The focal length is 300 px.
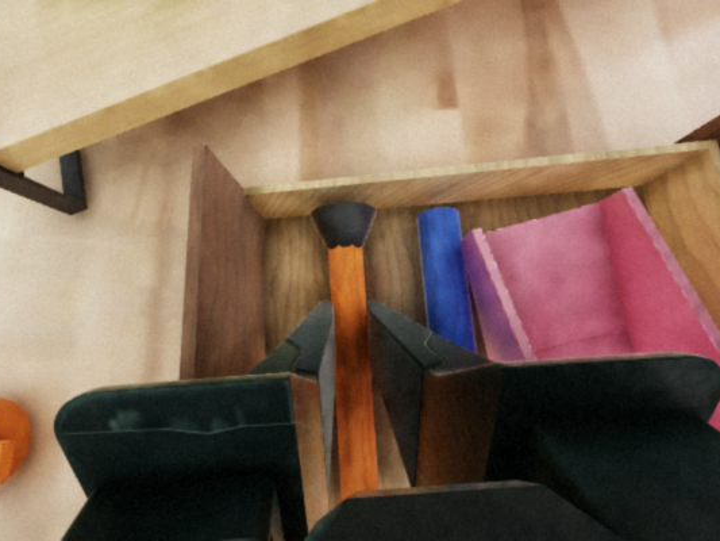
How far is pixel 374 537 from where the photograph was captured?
2.0cm

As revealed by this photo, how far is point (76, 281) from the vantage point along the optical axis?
0.129 m

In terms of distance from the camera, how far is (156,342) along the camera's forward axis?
12.3 centimetres

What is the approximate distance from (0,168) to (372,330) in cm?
15.2

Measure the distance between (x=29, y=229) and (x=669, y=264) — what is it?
0.256 metres

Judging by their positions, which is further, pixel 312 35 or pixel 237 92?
pixel 237 92

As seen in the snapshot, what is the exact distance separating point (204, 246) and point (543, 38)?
17.6cm

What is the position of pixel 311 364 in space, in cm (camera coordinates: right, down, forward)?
(-1.0, 1.9, 6.1)

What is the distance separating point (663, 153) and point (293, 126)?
0.135 meters

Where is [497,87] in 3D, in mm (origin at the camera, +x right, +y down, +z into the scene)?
(61, -83, 143)

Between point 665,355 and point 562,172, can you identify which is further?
point 562,172

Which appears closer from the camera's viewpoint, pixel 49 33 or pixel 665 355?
pixel 665 355

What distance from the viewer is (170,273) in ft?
0.422

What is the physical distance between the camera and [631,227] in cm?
9.8

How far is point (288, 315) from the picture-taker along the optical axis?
117mm

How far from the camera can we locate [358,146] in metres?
0.139

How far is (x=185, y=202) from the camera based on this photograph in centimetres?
13.6

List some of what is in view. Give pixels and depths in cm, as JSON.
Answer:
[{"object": "rod", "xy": [454, 292], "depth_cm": 10.3}]
